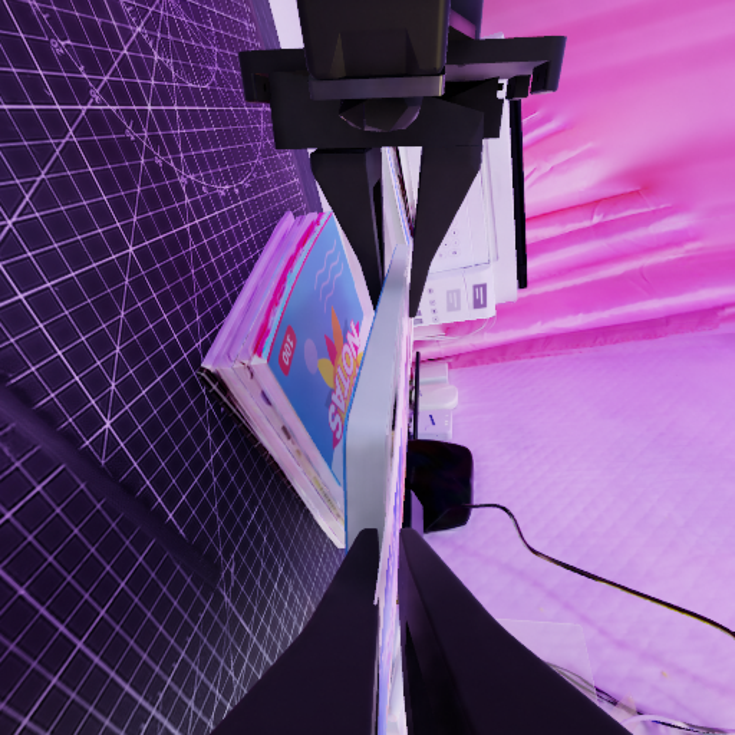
The image puts the colourful notebook located at column 270, row 408 at a depth of 21.7cm.
From the viewpoint of this photo, pixel column 25, row 116 is 13.0cm away.
Pixel column 30, row 317 appears at a camera distance of 12.6cm.
In camera coordinates, pixel column 56, row 395 has a depth of 13.1cm.
Relative to the camera, pixel column 323, row 566 sits at a depth of 31.6cm.
